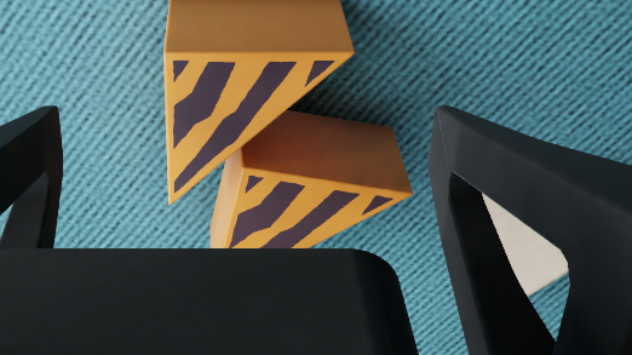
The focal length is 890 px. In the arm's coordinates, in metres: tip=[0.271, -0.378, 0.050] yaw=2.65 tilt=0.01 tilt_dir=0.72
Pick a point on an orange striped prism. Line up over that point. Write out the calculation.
Orange striped prism: at (268, 66)
Going straight down, the gripper lands at: (243, 76)
Gap right in the image ≈ 0.006 m
Gap up in the image ≈ 0.002 m
Image right, in the arm's axes = (cos(yaw), sin(yaw)) = (cos(2.65), sin(2.65)) = (-0.882, 0.472)
Image up, in the arm's axes = (-sin(yaw), cos(yaw)) = (-0.472, -0.882)
Move = gap right × image right + gap up × image up = 0.006 × (-0.882, 0.472) + 0.002 × (-0.472, -0.882) = (-0.006, 0.001) m
Goal = tip + move = (0.271, -0.378) + (-0.006, 0.001) = (0.265, -0.377) m
Distance to move = √((-0.006)² + 0.001²) = 0.006 m
Lined up to begin with (within 0.02 m)? 0.006 < 0.02, so yes
